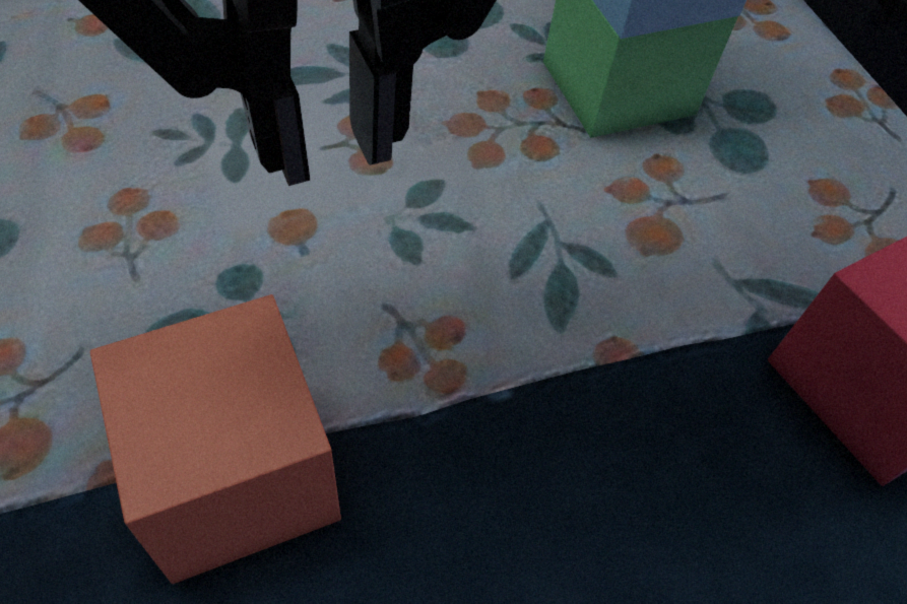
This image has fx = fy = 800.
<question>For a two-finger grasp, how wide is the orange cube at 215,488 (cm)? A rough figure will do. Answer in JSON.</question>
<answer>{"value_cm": 7}</answer>
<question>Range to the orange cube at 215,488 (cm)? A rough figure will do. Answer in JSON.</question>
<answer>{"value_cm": 26}</answer>
